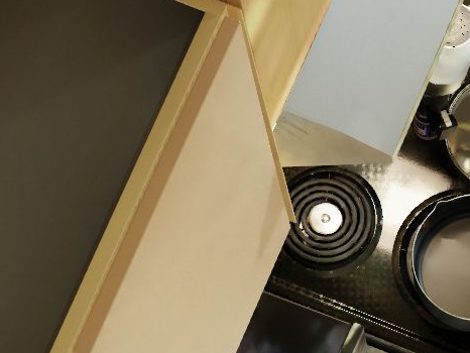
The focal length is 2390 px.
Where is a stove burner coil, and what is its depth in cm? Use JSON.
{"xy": [322, 223], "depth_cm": 387.4}
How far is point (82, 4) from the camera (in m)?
2.59
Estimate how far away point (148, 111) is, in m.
2.54
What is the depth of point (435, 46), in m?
3.13
